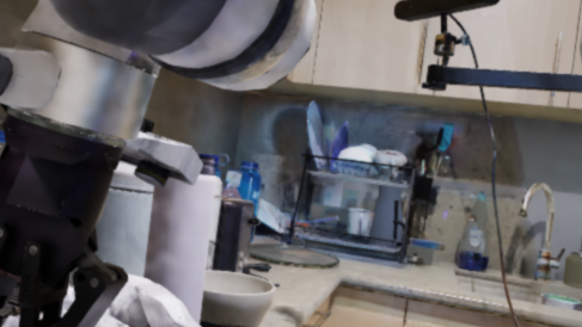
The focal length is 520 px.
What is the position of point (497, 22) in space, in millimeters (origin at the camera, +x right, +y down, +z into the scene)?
(679, -465, 1716)

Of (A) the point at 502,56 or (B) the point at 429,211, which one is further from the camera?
(B) the point at 429,211

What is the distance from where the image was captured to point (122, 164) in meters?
0.876

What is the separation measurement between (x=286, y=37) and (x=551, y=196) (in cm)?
177.6

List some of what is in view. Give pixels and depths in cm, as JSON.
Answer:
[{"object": "glass lid", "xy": [271, 255], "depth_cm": 150.6}, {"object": "soap bottle", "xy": [484, 250], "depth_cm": 190.5}]

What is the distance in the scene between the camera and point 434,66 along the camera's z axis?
0.778 m

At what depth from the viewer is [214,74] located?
0.283 meters

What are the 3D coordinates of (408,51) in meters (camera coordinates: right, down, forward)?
(0.400, -0.382, 1.785)

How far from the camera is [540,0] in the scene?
1.686 m

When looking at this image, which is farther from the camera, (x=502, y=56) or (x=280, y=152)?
(x=280, y=152)

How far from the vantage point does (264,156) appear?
7.283 feet

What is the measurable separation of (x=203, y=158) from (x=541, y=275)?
161.5 cm

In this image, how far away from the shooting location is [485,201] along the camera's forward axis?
6.531ft

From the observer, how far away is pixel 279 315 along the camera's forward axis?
97.7 cm

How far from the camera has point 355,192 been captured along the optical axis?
2.116 meters

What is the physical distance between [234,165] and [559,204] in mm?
1284

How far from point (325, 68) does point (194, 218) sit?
1339 millimetres
